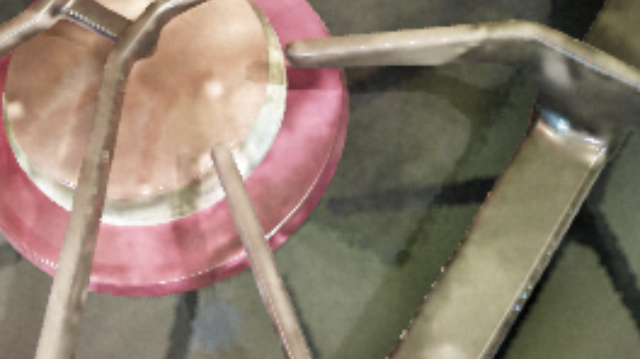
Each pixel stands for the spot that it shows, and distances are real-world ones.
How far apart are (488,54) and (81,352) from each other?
137 millimetres

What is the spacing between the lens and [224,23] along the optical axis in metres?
0.285

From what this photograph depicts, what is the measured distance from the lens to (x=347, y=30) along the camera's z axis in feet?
1.024

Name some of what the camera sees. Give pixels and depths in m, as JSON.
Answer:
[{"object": "grate", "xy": [568, 158], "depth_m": 0.257}]

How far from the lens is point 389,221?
285mm

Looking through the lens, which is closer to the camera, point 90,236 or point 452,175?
point 90,236

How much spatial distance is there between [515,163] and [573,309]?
4.5 centimetres

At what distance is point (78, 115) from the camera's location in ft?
0.908

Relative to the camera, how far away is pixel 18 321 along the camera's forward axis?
0.286 m

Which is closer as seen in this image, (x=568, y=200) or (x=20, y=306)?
(x=568, y=200)

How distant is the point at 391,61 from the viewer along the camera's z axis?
0.824 ft

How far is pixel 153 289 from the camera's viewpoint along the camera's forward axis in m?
0.281

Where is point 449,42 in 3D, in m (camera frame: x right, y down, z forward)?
(0.032, -0.033, 0.245)

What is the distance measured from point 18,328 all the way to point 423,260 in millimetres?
116

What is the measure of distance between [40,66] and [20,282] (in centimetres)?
6.2

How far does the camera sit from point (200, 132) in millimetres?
272

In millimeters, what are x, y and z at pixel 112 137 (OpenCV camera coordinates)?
(-51, -10, 248)
